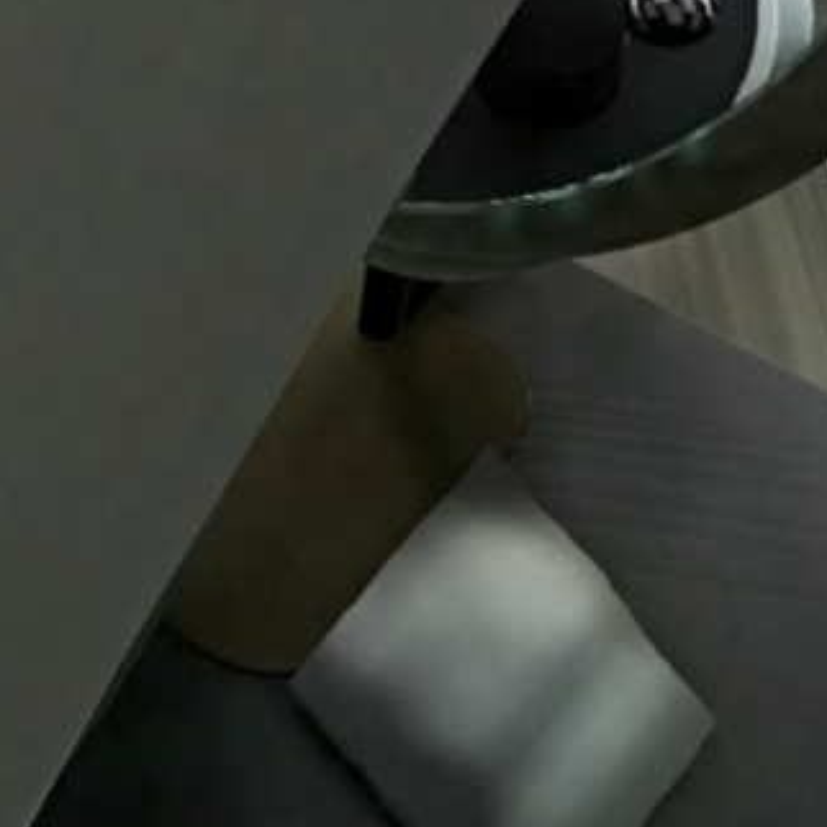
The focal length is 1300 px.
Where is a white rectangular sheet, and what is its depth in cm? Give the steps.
Pixel: (491, 705)
Endpoints: (375, 577), (649, 815)
Size in the image = √((649 − 375)² + (815 − 577)²) = 363 px
Actual size ≈ 5.3 cm
Depth = focal length × actual size ÷ size in the image = 1300 × 5.3 ÷ 363 = 19.0 cm
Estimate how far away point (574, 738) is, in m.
0.187
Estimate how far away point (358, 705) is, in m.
0.190
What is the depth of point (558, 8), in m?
0.142
